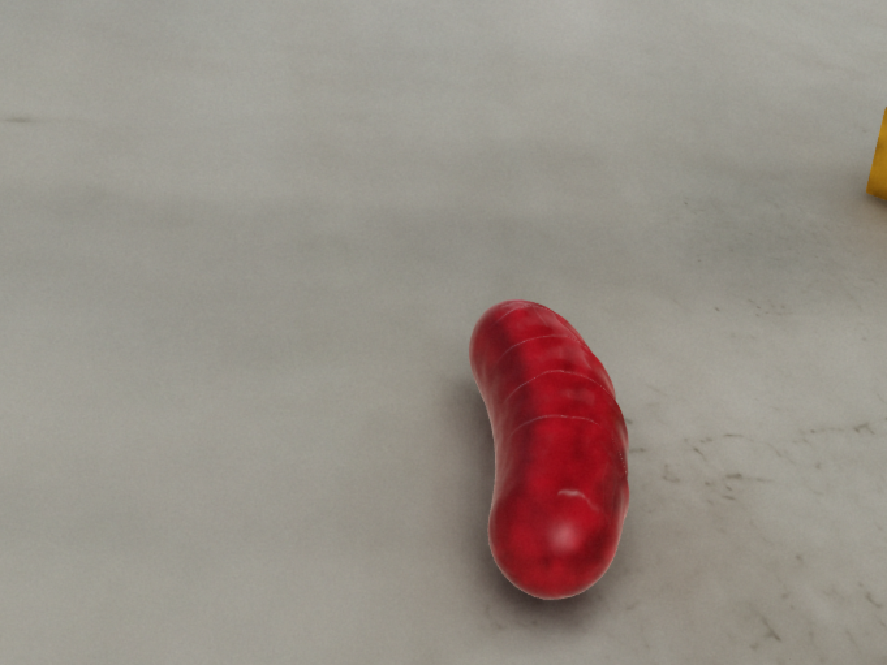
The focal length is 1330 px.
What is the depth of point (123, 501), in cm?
27.1
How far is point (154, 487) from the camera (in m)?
0.277
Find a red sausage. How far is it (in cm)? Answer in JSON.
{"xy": [533, 431], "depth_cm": 27.0}
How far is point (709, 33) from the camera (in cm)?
65.0
